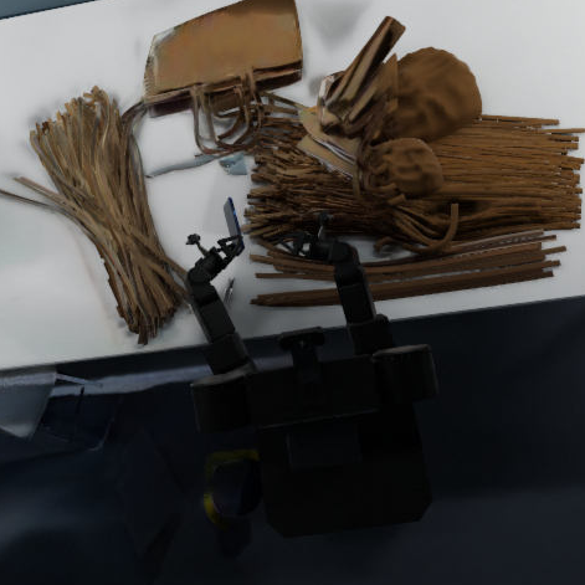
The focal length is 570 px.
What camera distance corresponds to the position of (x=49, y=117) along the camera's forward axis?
2.041 metres

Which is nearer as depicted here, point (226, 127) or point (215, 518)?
point (226, 127)

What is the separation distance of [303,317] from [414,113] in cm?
71.3

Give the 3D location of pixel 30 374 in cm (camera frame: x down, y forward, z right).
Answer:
(30.3, 206.3, -96.9)

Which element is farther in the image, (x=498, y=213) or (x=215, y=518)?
(x=215, y=518)

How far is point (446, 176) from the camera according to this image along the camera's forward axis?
172.6 centimetres

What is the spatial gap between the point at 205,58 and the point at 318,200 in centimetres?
71.2

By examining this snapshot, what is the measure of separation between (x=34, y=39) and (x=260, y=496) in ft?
6.620

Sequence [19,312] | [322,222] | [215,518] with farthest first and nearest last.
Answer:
1. [215,518]
2. [19,312]
3. [322,222]

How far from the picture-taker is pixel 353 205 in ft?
5.609

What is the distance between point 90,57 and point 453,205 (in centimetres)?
144.1

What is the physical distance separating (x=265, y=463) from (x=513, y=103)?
1527 mm

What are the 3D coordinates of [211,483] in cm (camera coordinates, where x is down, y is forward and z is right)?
(78.6, 232.7, -33.3)

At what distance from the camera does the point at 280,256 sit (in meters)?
1.801

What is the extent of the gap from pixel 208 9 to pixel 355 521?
6.402 feet

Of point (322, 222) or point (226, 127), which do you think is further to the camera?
point (226, 127)

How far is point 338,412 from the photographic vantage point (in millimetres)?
1141

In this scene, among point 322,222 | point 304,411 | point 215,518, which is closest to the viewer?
point 304,411

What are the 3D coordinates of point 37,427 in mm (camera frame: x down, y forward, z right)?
(510, 2107, -960)

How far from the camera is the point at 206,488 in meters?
2.347

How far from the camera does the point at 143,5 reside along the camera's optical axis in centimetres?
212.0

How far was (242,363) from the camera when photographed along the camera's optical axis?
156.8 cm

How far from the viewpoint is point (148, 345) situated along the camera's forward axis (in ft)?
5.845
